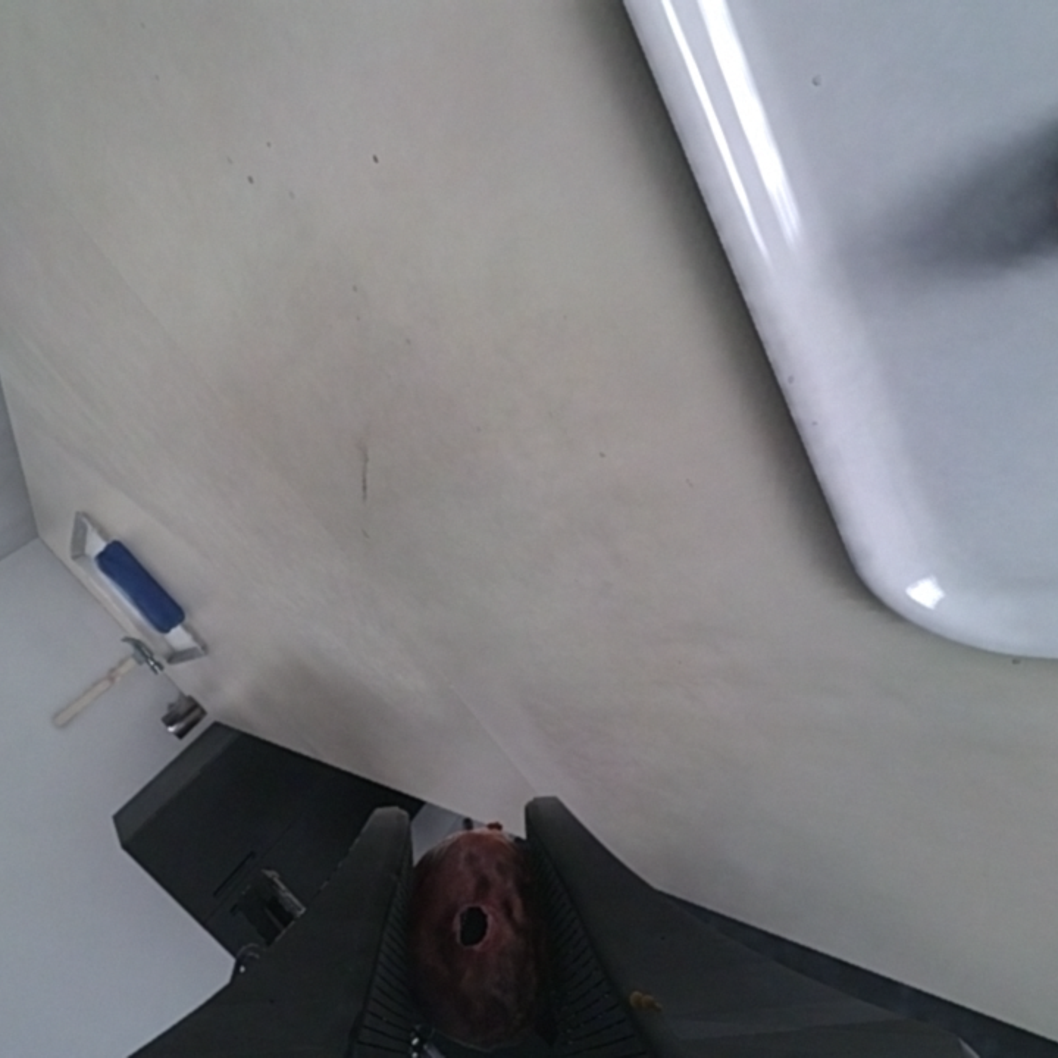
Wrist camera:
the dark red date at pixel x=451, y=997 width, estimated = 2.1 cm
